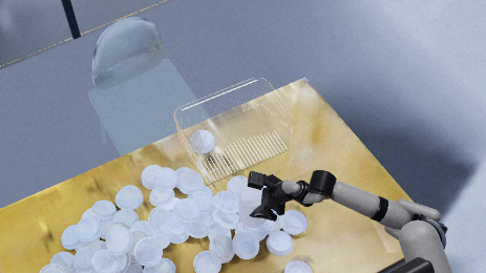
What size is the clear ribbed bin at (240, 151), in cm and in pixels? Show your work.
True size ≈ 37.1 cm
Opposite edges: (184, 150), (286, 106)
Size in the image = √((286 − 184)² + (150 − 106)²) = 111 px
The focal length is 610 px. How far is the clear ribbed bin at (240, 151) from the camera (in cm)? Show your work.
Distance from the camera = focal length × true size ÷ size in the image = 610 × 37.1 ÷ 111 = 203.9 cm
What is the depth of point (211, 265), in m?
1.839
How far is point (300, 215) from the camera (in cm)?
191.1
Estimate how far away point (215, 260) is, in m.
1.846
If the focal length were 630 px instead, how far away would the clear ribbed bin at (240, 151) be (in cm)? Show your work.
Distance from the camera = focal length × true size ÷ size in the image = 630 × 37.1 ÷ 111 = 210.6 cm
